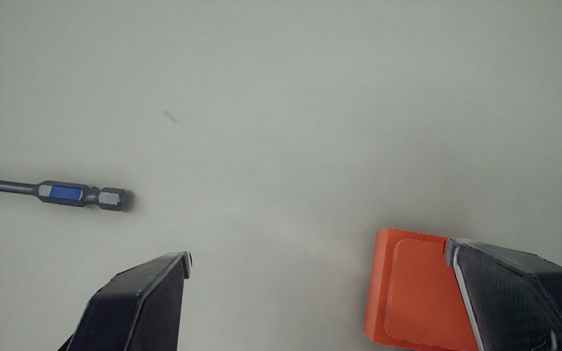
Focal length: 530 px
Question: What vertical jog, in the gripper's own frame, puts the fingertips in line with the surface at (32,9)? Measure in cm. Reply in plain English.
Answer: From the hand camera's perspective, the surface at (32,9) is offset from the gripper centerline by 3.2 cm up.

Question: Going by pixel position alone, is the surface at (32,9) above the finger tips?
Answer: Yes.

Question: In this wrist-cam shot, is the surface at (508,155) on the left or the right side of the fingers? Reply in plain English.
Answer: For alignment with the surface at (508,155), the direction of travel is right.

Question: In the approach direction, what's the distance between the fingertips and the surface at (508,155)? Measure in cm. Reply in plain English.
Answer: Counting only the direction the gripper points, the surface at (508,155) is ahead of the jaw tips by 6.5 cm.

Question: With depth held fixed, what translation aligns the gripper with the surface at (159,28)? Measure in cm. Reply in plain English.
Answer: Centering the claw on the surface at (159,28) means moving it 4.5 cm to the left and 2.7 cm up.

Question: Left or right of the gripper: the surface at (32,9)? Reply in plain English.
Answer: Relative to my fingers, the surface at (32,9) is on my left.

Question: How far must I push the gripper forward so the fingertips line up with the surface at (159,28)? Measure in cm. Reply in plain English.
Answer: The forward distance from the fingertips along the gripper's axis to the surface at (159,28) is 9.5 cm.

